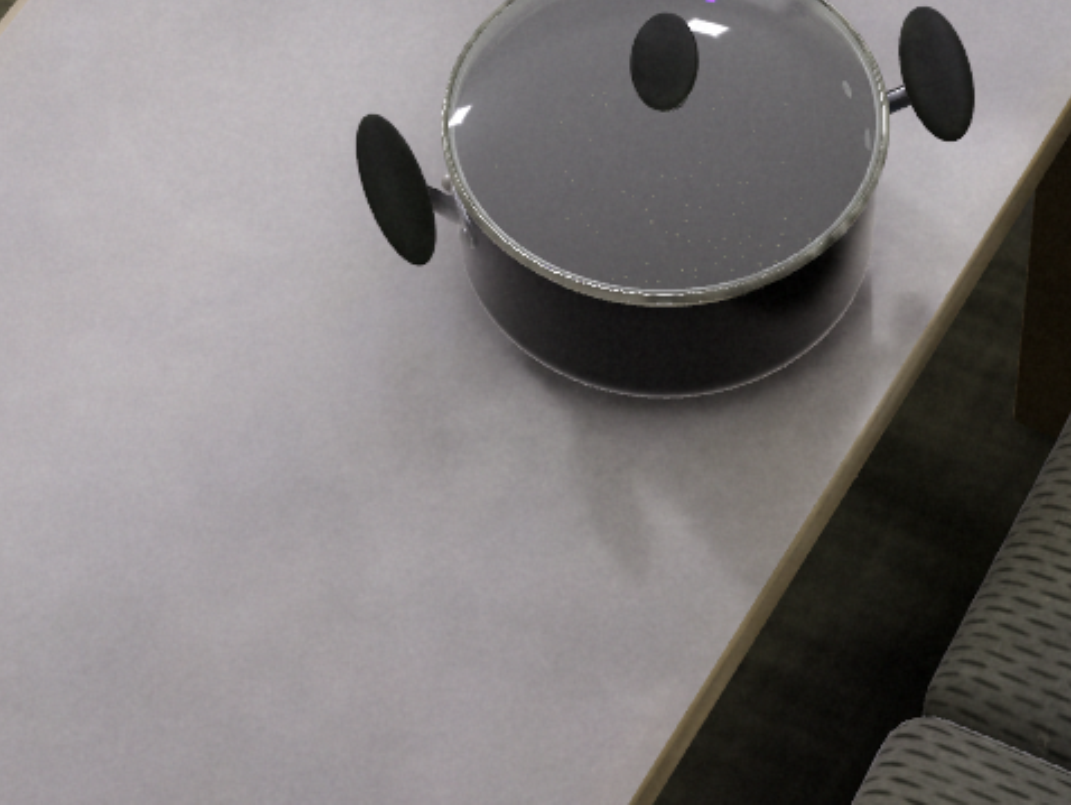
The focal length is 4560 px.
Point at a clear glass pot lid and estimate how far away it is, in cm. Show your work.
Position in the image: (626, 149)
Edge pixels: (441, 126), (889, 126)
Size in the image = 889 - 441 = 448 px
True size ≈ 23.3 cm
Depth = focal length · true size / size in the image = 4560 · 23.3 / 448 = 237.2 cm
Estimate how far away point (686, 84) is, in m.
2.328
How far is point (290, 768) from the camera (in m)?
2.285
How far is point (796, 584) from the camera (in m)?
2.867
